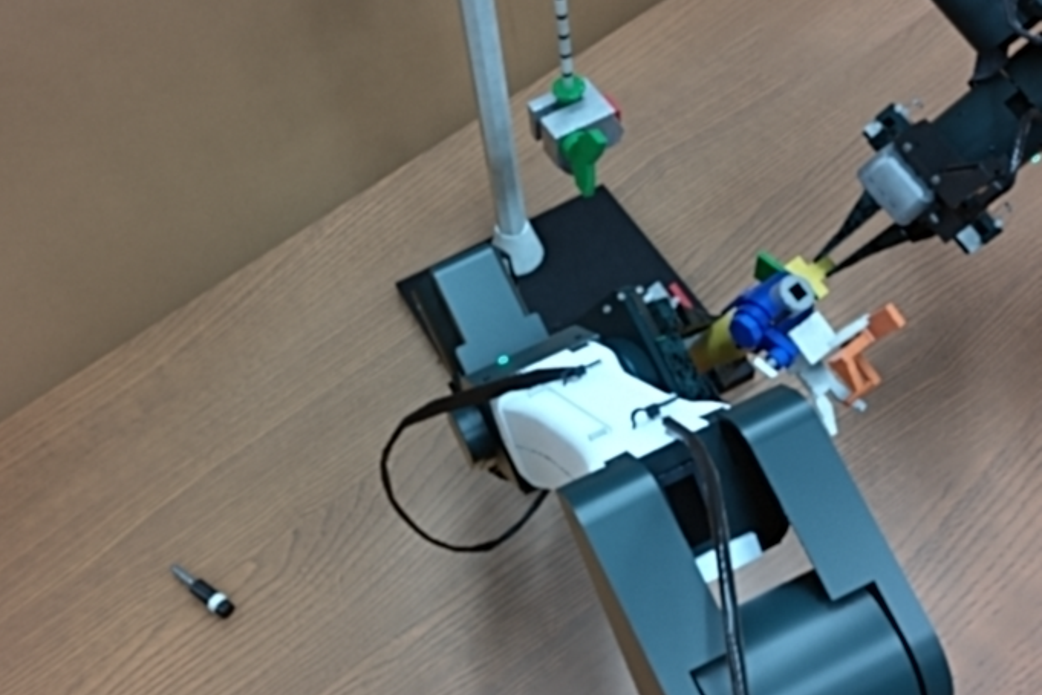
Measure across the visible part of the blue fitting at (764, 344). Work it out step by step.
Physical size ≈ 4.6 cm
Edge pixels: (734, 312), (787, 368)
Size in pixels = √((787 − 734)² + (368 − 312)²) = 77 px
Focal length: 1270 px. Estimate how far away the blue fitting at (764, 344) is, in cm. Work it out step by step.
Distance from the camera = focal length × physical size / size in pixels = 1270 × 4.6 / 77 = 75.9 cm
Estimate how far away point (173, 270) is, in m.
1.069
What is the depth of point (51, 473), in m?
1.019
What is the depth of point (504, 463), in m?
0.648
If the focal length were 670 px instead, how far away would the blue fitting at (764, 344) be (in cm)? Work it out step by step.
Distance from the camera = focal length × physical size / size in pixels = 670 × 4.6 / 77 = 40.0 cm
